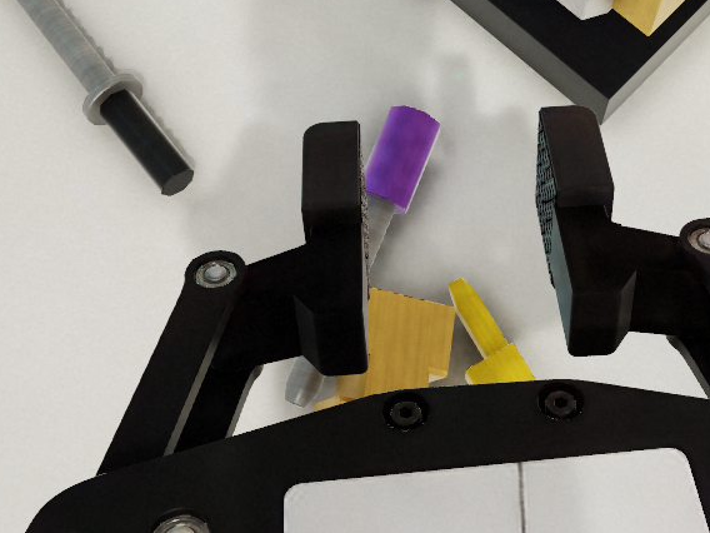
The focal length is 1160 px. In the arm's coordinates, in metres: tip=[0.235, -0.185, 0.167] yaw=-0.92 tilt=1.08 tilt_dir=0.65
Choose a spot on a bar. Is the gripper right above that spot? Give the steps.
Bar: at (144, 139)
Spot straight below the gripper: (448, 334)
Gap right in the image ≈ -0.071 m
Gap up in the image ≈ 0.054 m
Image right, in the arm's axes = (cos(yaw), sin(yaw)) = (cos(-0.92), sin(-0.92)) = (0.606, -0.796)
Image up, in the arm's axes = (-sin(yaw), cos(yaw)) = (0.796, 0.606)
Move = gap right × image right + gap up × image up = -0.071 × (0.606, -0.796) + 0.054 × (0.796, 0.606) = (0.000, 0.089) m
Target = tip + move = (0.235, -0.185) + (0.000, 0.089) = (0.235, -0.096) m
Distance to move = √(0.000² + 0.089²) = 0.089 m
Lined up (within 0.02 m)? 0.089 ≥ 0.02, so no
